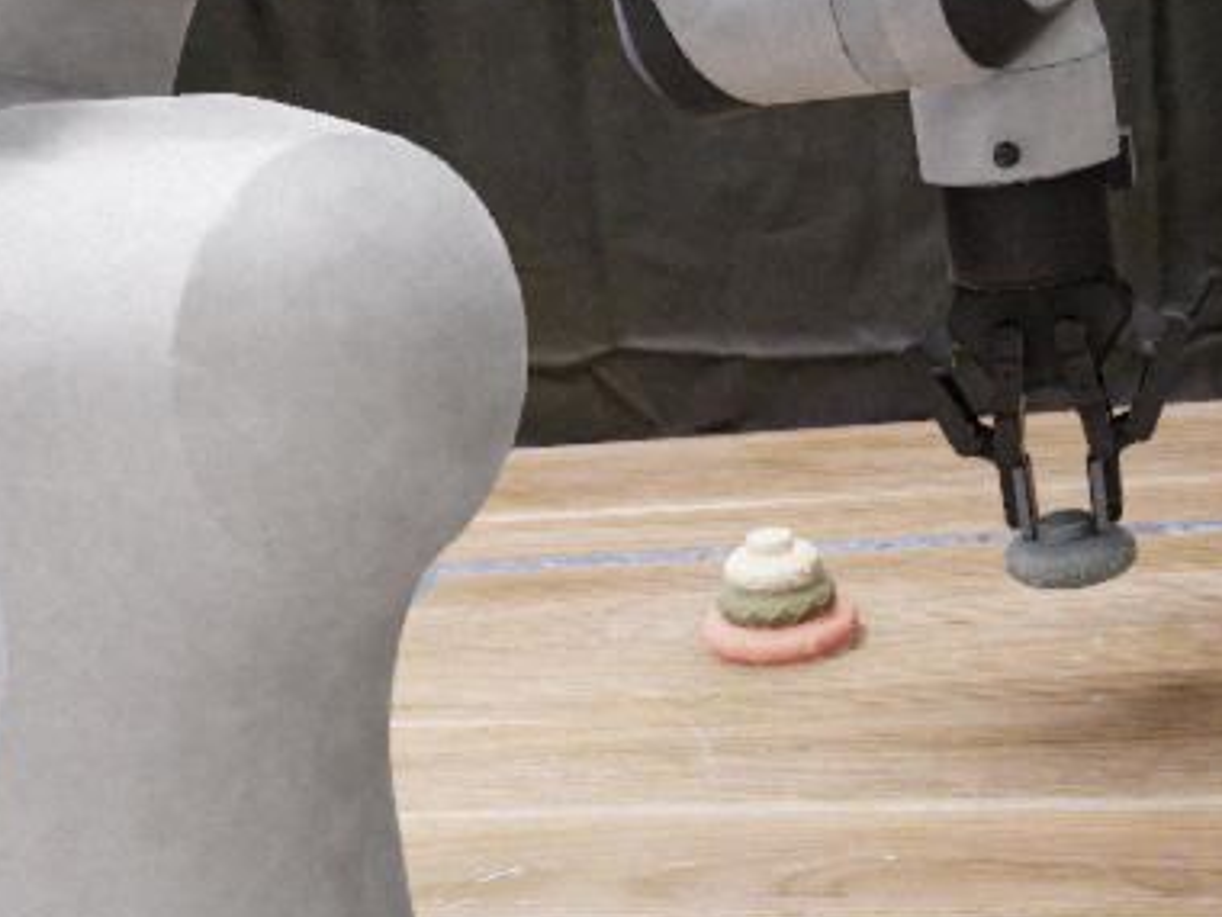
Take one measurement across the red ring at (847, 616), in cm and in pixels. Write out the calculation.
True span ~ 8.3 cm
Edges: (708, 645), (858, 622)
Span in the image = sqrt((858 - 708)**2 + (645 - 622)**2) = 152 px
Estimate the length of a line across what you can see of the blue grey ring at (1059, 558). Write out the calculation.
True span ~ 5.9 cm
Edges: (1007, 548), (1137, 548)
Span in the image = 1137 - 1007 = 130 px
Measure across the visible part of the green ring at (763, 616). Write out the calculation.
True span ~ 6.5 cm
Edges: (717, 610), (835, 594)
Span in the image = sqrt((835 - 717)**2 + (610 - 594)**2) = 119 px
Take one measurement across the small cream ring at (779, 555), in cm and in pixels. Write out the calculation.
True span ~ 5.2 cm
Edges: (726, 561), (822, 561)
Span in the image = 822 - 726 = 96 px
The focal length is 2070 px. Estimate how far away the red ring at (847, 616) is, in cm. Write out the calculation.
Depth = focal length * true span / span in the image = 2070 * 8.3 / 152 = 113.0 cm
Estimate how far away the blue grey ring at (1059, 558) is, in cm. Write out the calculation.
Depth = focal length * true span / span in the image = 2070 * 5.9 / 130 = 93.9 cm
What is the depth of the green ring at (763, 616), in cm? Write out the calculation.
Depth = focal length * true span / span in the image = 2070 * 6.5 / 119 = 113.1 cm
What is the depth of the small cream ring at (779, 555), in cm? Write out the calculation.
Depth = focal length * true span / span in the image = 2070 * 5.2 / 96 = 112.1 cm
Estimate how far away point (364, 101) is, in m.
1.523
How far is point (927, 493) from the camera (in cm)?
136.3
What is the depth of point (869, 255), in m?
1.498
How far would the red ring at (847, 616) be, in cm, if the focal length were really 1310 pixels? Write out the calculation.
Depth = focal length * true span / span in the image = 1310 * 8.3 / 152 = 71.5 cm
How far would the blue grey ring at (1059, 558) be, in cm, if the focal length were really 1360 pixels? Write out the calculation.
Depth = focal length * true span / span in the image = 1360 * 5.9 / 130 = 61.7 cm
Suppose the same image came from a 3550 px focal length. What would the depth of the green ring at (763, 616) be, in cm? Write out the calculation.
Depth = focal length * true span / span in the image = 3550 * 6.5 / 119 = 193.9 cm
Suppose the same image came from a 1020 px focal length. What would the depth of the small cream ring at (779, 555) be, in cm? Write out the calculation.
Depth = focal length * true span / span in the image = 1020 * 5.2 / 96 = 55.2 cm
